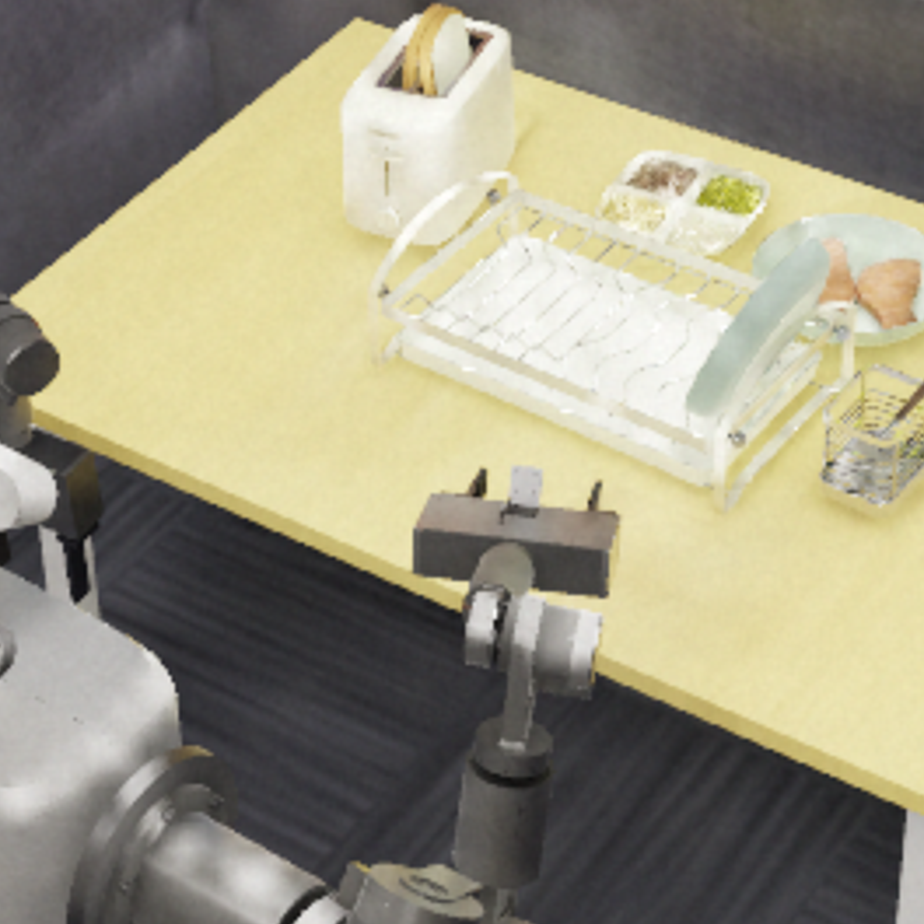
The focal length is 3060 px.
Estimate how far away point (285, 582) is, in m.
3.983
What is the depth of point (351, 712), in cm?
378.1
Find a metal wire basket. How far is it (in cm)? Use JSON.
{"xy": [901, 470], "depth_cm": 295.7}
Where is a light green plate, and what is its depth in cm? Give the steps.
Position in the image: (775, 309)
Edge pixels: (686, 412), (825, 250)
Apparent span = sqrt((825 - 686)^2 + (412 - 250)^2) = 213 px
True span: about 20.4 cm
Distance from the camera = focal length * true span / apparent span = 3060 * 20.4 / 213 = 293.1 cm
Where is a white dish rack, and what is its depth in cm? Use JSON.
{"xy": [834, 323], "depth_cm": 303.9}
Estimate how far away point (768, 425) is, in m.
3.041
